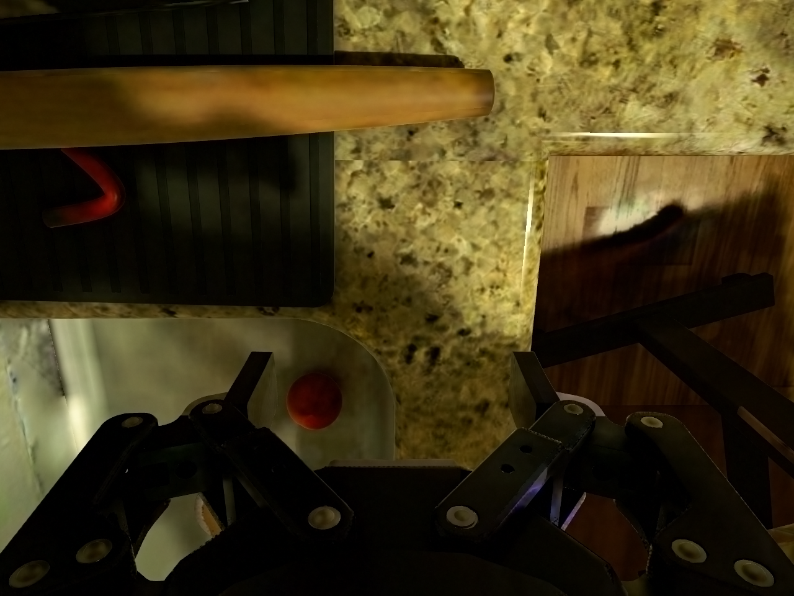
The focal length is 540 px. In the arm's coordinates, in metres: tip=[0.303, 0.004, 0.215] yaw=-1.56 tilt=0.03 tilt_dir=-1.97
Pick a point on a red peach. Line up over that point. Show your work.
Red peach: pixel (304, 401)
Where the gripper would land: (388, 246)
Gap right in the image ≈ -0.093 m
Gap up in the image ≈ -0.224 m
Image right, in the arm's axes = (cos(yaw), sin(yaw)) = (cos(-1.56), sin(-1.56)) = (0.011, -1.000)
Image up, in the arm's axes = (-sin(yaw), cos(yaw)) = (1.000, 0.011)
Move = gap right · image right + gap up · image up = -0.093 · (0.011, -1.000) + (-0.224) · (1.000, 0.011) = (-0.225, 0.091) m
New position = tip + move = (0.303, 0.004) + (-0.225, 0.091) = (0.078, 0.095) m
Length of the move = √((-0.225)² + 0.091²) = 0.243 m
Lined up already (within 0.02 m)? 0.243 ≥ 0.02, so no
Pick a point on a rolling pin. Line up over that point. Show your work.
Rolling pin: pixel (100, 120)
Where the gripper would land: (388, 246)
Gap right in the image ≈ -0.152 m
Gap up in the image ≈ 0.084 m
Image right, in the arm's axes = (cos(yaw), sin(yaw)) = (cos(-1.56), sin(-1.56)) = (0.011, -1.000)
Image up, in the arm's axes = (-sin(yaw), cos(yaw)) = (1.000, 0.011)
Move = gap right · image right + gap up · image up = -0.152 · (0.011, -1.000) + 0.084 · (1.000, 0.011) = (0.082, 0.153) m
New position = tip + move = (0.303, 0.004) + (0.082, 0.153) = (0.385, 0.157) m
Length of the move = √(0.082² + 0.153²) = 0.174 m
Lined up already (within 0.02 m)? 0.174 ≥ 0.02, so no
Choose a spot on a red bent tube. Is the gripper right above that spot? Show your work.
Red bent tube: pixel (107, 208)
Where the gripper would land: (388, 246)
Gap right in the image ≈ -0.172 m
Gap up in the image ≈ 0.032 m
Image right, in the arm's axes = (cos(yaw), sin(yaw)) = (cos(-1.56), sin(-1.56)) = (0.011, -1.000)
Image up, in the arm's axes = (-sin(yaw), cos(yaw)) = (1.000, 0.011)
Move = gap right · image right + gap up · image up = -0.172 · (0.011, -1.000) + 0.032 · (1.000, 0.011) = (0.030, 0.172) m
New position = tip + move = (0.303, 0.004) + (0.030, 0.172) = (0.333, 0.176) m
Length of the move = √(0.030² + 0.172²) = 0.175 m
Lined up (within 0.02 m)? 0.175 ≥ 0.02, so no
